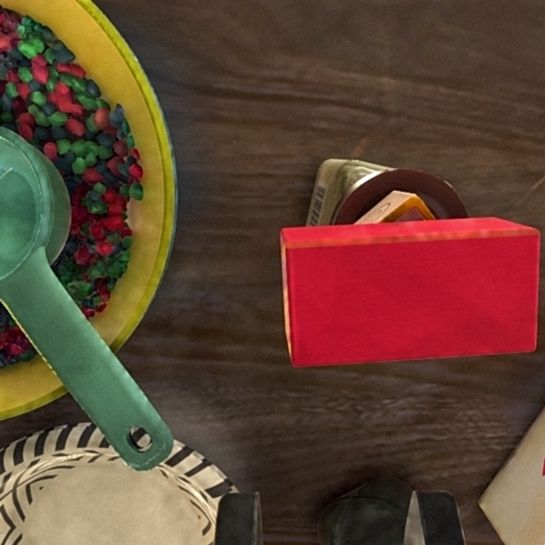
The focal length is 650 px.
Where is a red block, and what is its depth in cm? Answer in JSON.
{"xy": [347, 274], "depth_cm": 14.7}
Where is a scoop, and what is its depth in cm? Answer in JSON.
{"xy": [49, 305], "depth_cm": 23.1}
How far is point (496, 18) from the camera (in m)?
0.295
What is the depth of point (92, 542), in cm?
33.2
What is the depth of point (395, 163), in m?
0.307
